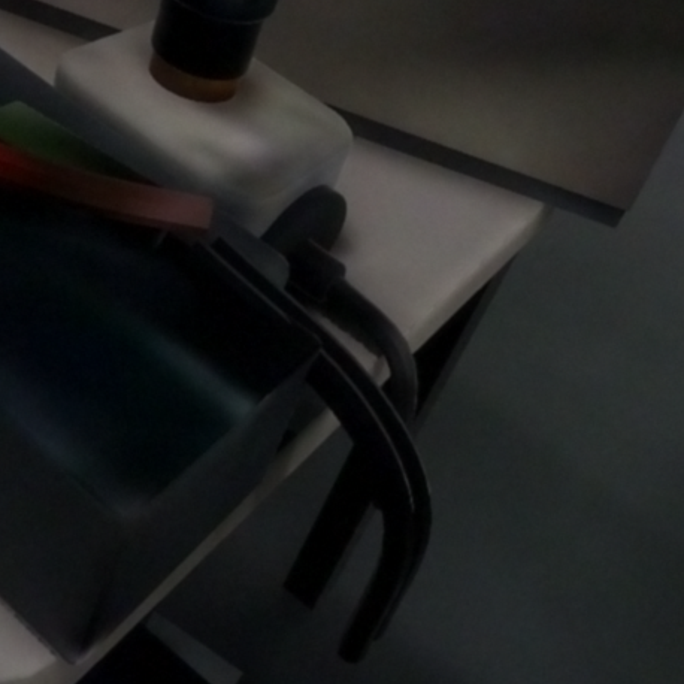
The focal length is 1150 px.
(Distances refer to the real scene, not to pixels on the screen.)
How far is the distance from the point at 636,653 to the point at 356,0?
42.23 inches

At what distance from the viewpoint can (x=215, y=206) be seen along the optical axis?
304 millimetres

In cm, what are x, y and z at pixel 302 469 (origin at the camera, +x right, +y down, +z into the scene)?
(-4.6, 14.8, 133.5)

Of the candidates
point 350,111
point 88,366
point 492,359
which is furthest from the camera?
point 492,359

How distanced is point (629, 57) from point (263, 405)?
212mm

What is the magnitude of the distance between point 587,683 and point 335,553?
328 mm

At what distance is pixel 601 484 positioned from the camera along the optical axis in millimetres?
1498

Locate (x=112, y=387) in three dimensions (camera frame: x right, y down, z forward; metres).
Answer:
(-0.046, 0.009, 0.227)

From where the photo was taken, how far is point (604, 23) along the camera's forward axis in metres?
0.378

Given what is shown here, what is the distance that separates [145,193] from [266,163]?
0.257ft

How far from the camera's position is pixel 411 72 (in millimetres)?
409

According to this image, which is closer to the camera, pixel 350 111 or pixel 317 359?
pixel 317 359

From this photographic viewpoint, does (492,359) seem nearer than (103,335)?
No

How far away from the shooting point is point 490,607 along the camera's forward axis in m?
1.278

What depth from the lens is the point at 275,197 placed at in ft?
1.047

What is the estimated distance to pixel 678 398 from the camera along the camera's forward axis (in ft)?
5.590

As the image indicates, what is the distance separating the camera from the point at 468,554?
1325 mm

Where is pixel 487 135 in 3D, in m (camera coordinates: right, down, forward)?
(0.053, -0.076, 0.427)

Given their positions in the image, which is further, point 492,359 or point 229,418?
point 492,359

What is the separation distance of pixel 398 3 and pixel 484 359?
1.249 meters

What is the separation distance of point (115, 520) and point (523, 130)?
0.264 meters

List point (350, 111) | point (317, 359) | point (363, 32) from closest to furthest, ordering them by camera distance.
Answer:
point (317, 359) < point (363, 32) < point (350, 111)

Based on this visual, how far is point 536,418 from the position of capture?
1.554 m
